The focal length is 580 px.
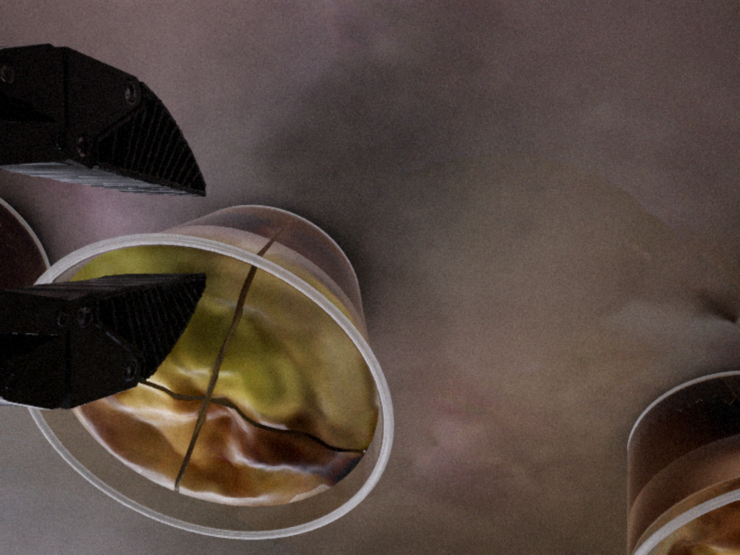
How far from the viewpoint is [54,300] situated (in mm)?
121

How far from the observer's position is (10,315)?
0.356 ft

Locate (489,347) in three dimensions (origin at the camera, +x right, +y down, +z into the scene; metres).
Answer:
(0.060, 0.035, 0.292)

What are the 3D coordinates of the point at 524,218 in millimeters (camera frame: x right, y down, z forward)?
(68, -26, 257)

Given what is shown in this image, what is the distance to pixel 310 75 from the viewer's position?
239 millimetres

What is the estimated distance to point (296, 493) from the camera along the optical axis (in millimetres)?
250

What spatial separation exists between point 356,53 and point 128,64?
9.8 centimetres

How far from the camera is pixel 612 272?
26.4 centimetres

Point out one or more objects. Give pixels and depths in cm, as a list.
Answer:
- filled clear container [263,517]: 25.5 cm

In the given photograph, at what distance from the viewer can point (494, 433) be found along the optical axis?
31.9 cm

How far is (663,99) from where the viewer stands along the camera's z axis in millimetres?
226

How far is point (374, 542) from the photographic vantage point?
14.91 inches

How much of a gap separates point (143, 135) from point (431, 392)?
20.8cm

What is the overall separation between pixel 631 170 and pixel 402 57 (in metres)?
0.105

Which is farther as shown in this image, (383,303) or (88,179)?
(383,303)

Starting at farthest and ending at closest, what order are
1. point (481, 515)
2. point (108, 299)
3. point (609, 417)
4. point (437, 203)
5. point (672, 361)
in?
point (481, 515)
point (609, 417)
point (672, 361)
point (437, 203)
point (108, 299)

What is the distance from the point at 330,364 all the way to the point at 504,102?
0.409 ft

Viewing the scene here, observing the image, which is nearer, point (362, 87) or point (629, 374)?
point (362, 87)
